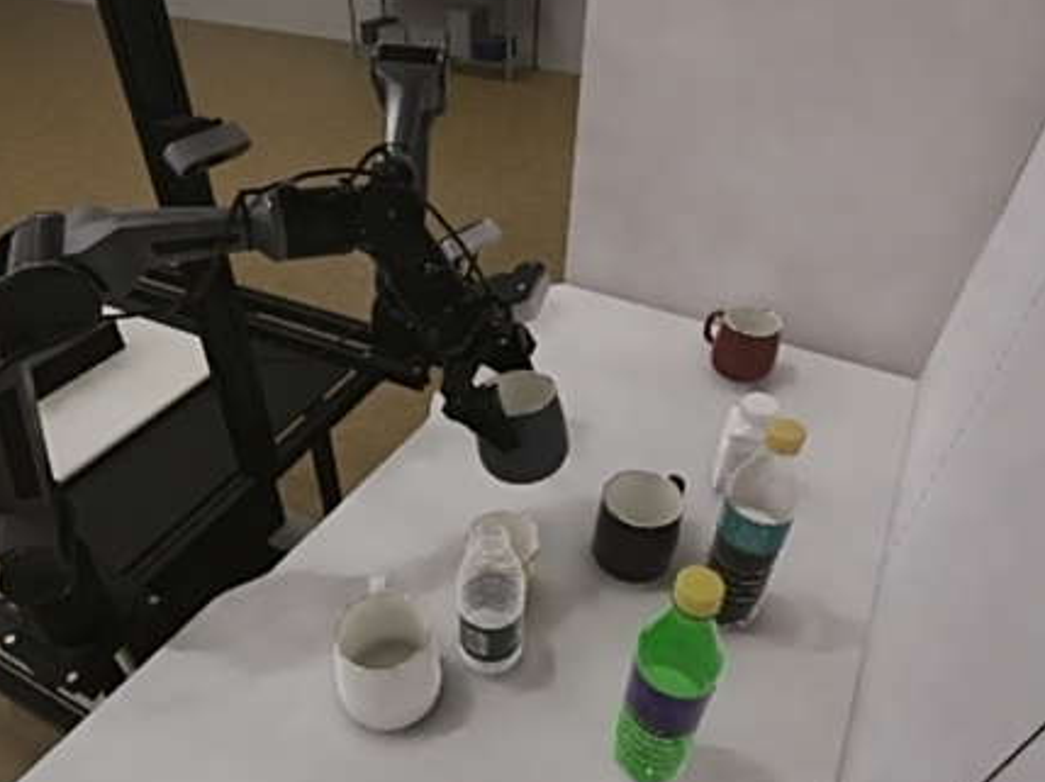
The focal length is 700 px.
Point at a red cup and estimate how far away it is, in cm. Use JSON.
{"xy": [746, 354], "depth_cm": 98.8}
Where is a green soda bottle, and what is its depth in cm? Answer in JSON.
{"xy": [649, 746], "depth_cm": 54.4}
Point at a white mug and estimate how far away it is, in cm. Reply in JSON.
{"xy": [390, 688], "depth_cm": 59.0}
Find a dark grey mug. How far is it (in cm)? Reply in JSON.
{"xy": [541, 422], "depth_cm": 64.7}
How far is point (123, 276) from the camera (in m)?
0.51
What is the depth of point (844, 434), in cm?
94.4
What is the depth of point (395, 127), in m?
0.86
